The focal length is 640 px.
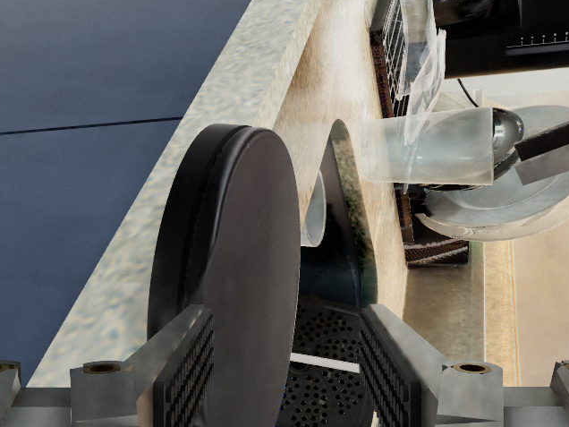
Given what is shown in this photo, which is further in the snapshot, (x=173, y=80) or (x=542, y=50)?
(x=542, y=50)

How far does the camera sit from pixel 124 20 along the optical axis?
0.66 m

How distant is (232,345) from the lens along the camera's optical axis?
27.1 centimetres

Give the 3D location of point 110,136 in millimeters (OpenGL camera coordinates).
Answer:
(-130, 57, -475)

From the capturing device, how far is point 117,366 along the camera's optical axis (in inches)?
4.13

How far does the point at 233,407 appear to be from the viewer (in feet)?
0.91

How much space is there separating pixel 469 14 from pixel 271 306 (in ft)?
2.83

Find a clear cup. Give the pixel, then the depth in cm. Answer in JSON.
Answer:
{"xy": [467, 132], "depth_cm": 64.3}

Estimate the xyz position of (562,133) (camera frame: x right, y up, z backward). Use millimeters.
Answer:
(265, 76, -605)

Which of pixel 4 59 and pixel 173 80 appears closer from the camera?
pixel 173 80

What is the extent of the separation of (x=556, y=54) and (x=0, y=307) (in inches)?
36.93

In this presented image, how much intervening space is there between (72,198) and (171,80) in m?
0.15

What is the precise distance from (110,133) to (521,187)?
0.65 metres

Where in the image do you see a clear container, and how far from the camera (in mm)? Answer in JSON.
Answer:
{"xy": [411, 19], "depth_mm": 811}

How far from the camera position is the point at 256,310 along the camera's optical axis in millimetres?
297

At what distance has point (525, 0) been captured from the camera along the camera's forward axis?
97.0 centimetres

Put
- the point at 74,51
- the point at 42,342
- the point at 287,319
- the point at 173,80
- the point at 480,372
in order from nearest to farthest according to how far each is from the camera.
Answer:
the point at 480,372 < the point at 42,342 < the point at 287,319 < the point at 173,80 < the point at 74,51

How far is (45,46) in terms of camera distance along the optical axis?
653 millimetres

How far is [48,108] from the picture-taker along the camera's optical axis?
1.763ft
